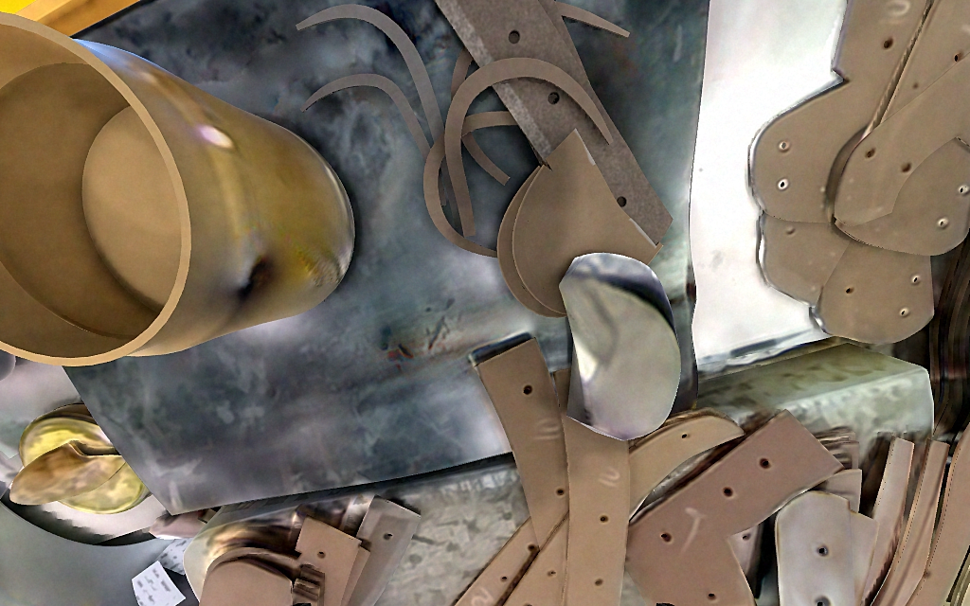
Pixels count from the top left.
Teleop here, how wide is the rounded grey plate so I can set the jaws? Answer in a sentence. My estimate is 47 millimeters.
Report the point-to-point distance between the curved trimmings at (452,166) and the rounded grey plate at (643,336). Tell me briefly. Just about 112 millimeters.
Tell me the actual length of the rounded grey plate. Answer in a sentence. It measures roughly 82 millimeters.
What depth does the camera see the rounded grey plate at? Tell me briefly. Looks like 135 millimeters.
